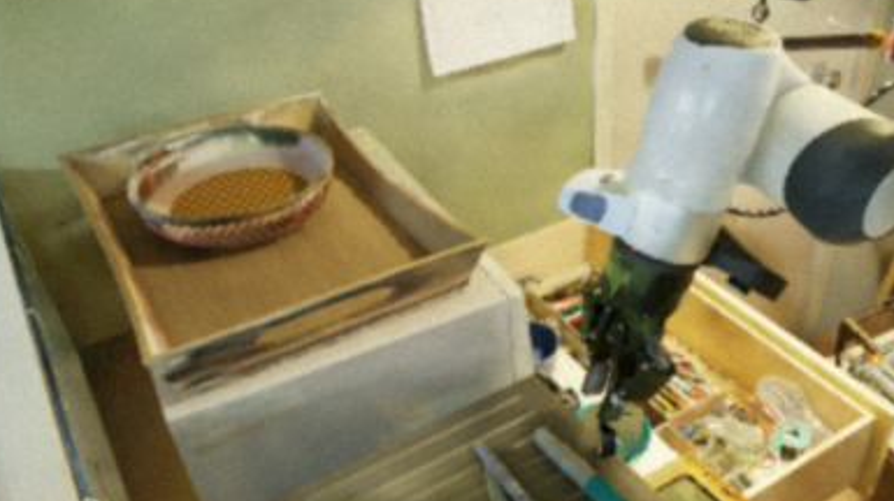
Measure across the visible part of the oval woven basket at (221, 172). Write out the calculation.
Actual span ≈ 24.7 cm
Opposite edges: (128, 186), (332, 186)
Span in the image = 332 - 128 = 204 px
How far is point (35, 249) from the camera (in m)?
1.235
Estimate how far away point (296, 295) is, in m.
0.937
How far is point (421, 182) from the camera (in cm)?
156.9
